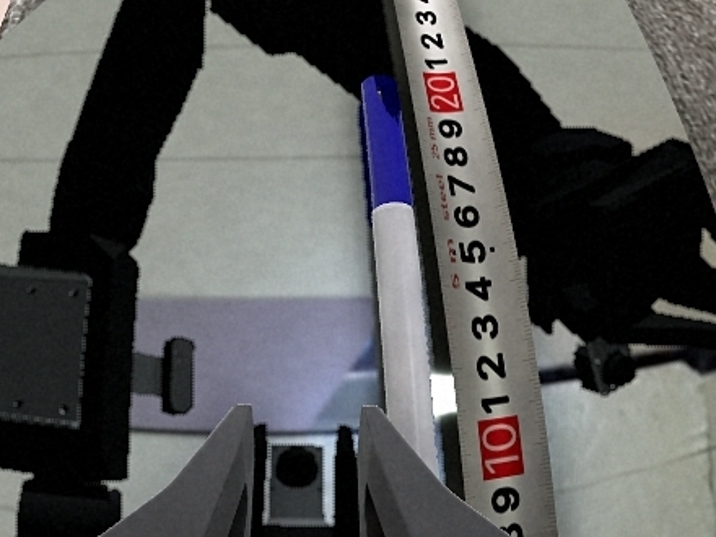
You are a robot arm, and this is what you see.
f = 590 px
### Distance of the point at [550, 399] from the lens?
Its depth is about 14.1 cm.

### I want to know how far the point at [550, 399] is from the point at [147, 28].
roughly 15.8 cm

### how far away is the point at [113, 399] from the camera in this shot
The point at [113, 399] sits about 13.1 cm away.

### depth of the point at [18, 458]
It's 12.3 cm away.

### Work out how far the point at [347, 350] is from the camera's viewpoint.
About 14.1 cm from the camera.

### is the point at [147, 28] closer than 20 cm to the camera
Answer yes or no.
Yes.

